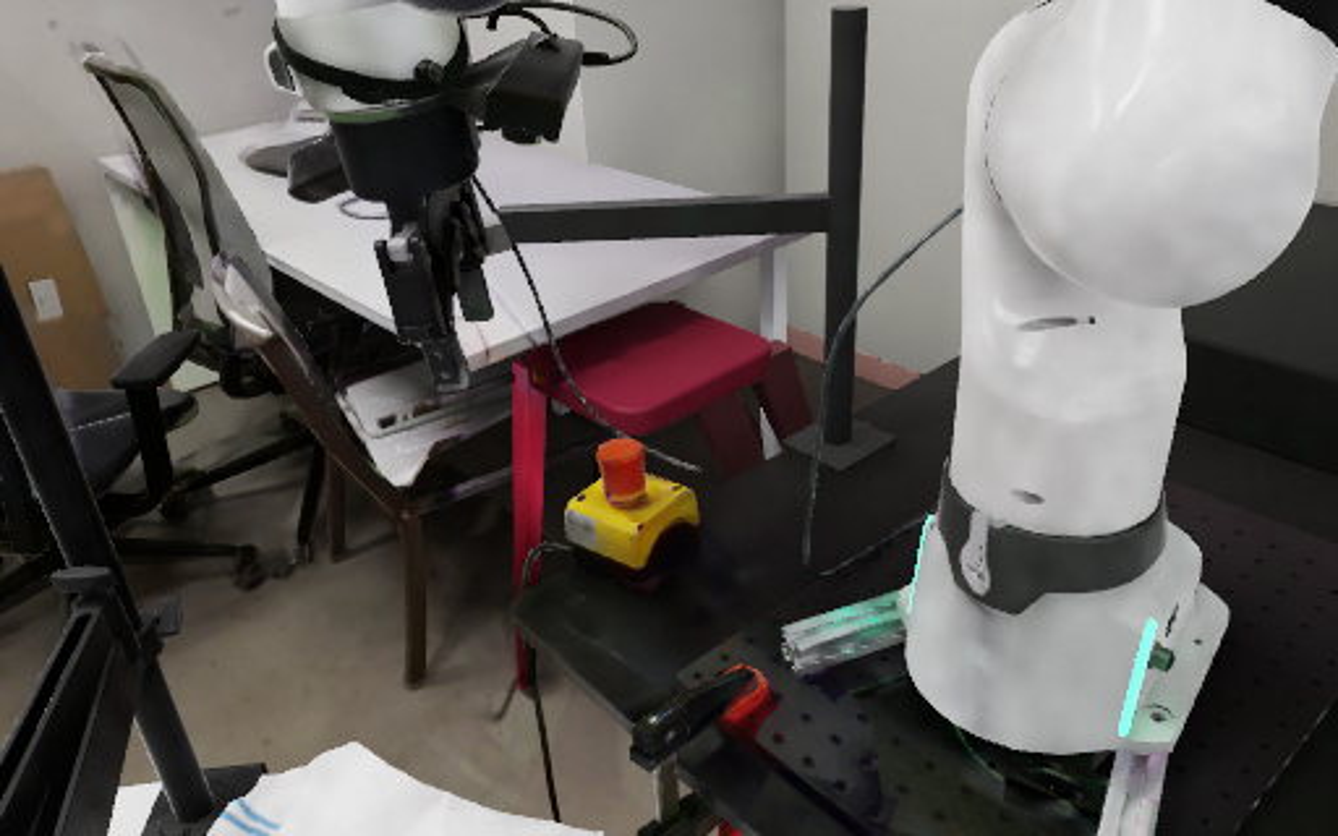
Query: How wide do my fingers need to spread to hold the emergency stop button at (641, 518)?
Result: To fit around the emergency stop button at (641, 518), the fingers should spread 0.105 m.
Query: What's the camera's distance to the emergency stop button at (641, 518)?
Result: Along the camera's viewing axis, the emergency stop button at (641, 518) is 0.743 m out.
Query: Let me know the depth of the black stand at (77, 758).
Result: In camera coordinates, the black stand at (77, 758) has a depth of 0.538 m.
